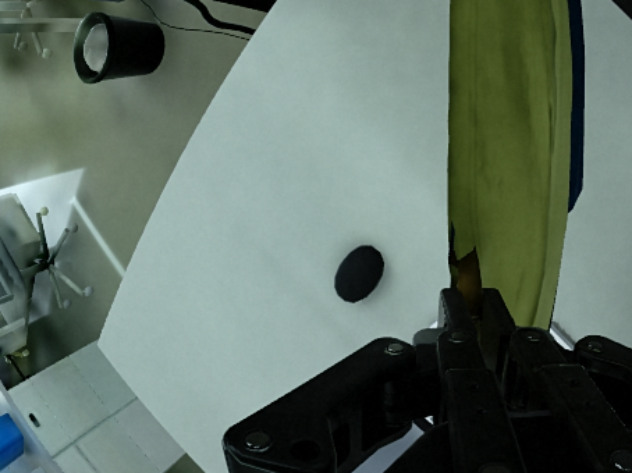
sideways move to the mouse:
Left by 6.0 centimeters
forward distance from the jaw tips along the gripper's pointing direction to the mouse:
40.1 centimeters
